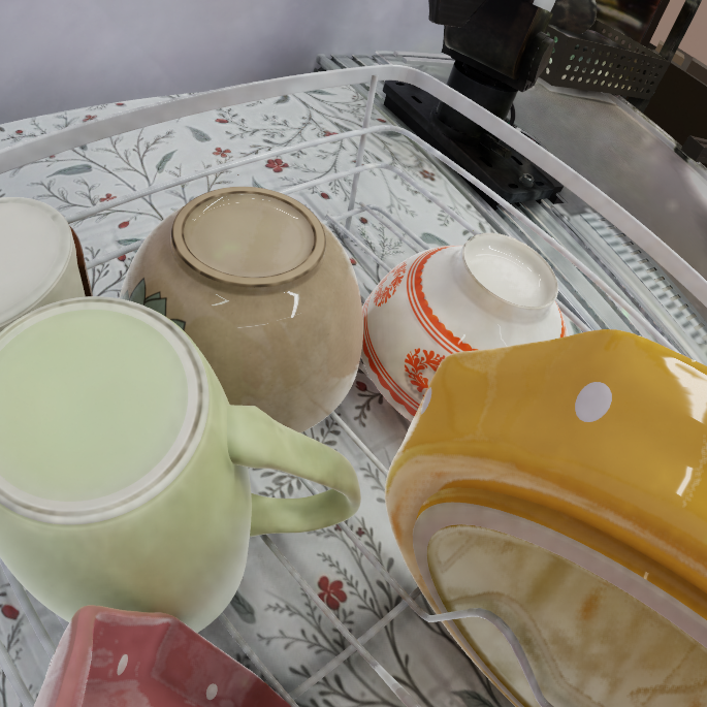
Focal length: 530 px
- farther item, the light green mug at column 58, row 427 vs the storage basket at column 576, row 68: The storage basket.
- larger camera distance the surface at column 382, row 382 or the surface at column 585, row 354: The surface at column 382, row 382.
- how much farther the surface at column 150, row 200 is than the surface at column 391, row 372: 10.1 cm.
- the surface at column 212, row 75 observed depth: 52.0 cm.
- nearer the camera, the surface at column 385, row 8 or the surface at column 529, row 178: The surface at column 529, row 178.
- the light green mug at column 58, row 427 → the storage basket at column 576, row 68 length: 82.0 cm.
